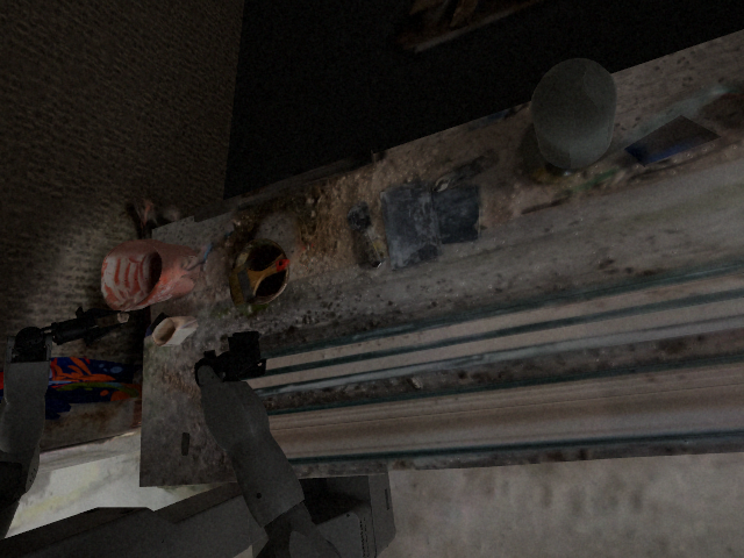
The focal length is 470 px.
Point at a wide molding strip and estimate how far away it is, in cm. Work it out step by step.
Position in the image: (512, 426)
Endpoints: (504, 381), (512, 449)
Apparent size = √((512 − 504)² + (449 − 381)²) = 68 px
Physical size ≈ 15.2 cm
Depth = focal length × physical size / apparent size = 470 × 15.2 / 68 = 105.1 cm
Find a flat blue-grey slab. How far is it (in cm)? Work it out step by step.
Position in the image: (403, 209)
Endpoints: (404, 189), (415, 262)
Apparent size = √((415 − 404)² + (262 − 189)²) = 74 px
Physical size ≈ 20.3 cm
Depth = focal length × physical size / apparent size = 470 × 20.3 / 74 = 128.9 cm
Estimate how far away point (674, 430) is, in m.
0.939
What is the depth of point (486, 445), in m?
1.086
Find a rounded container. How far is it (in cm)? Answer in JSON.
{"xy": [581, 115], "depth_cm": 87.4}
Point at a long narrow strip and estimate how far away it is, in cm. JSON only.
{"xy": [341, 360], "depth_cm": 127.6}
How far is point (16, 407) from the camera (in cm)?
119.1
